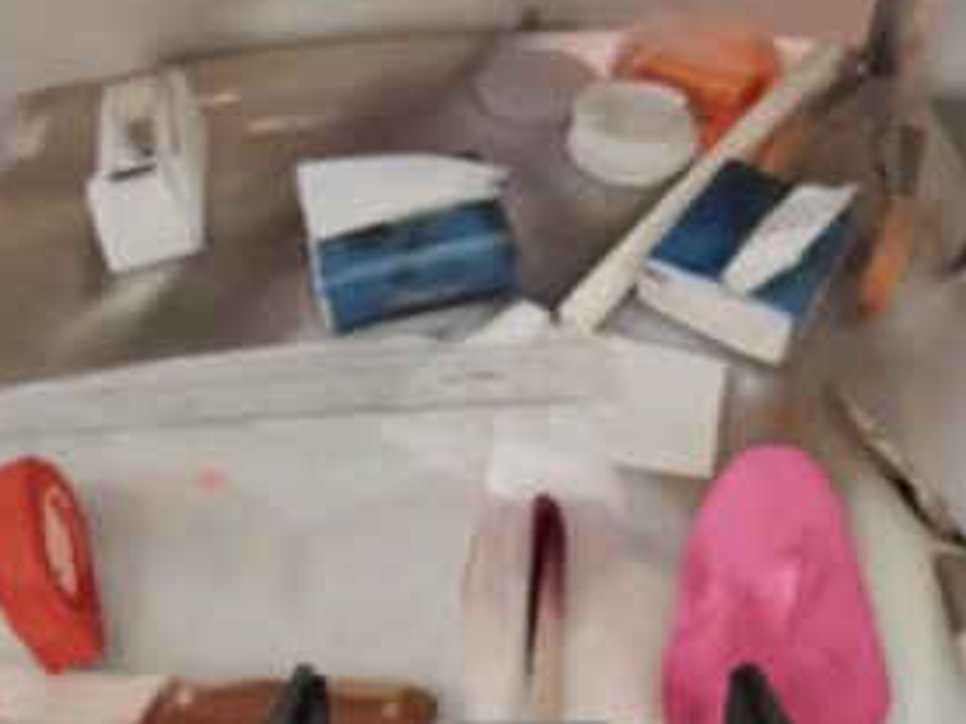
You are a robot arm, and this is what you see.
Q: Estimate the true distance between the short white cylinder at column 649, row 145 and the white tape dispenser at column 131, row 208. Use centimetres. Leave out the unit.
A: 31.6
Q: For my lab report, what is the width of the short white cylinder at column 649, row 145? Use centimetres. Leave out the unit.
A: 8.2
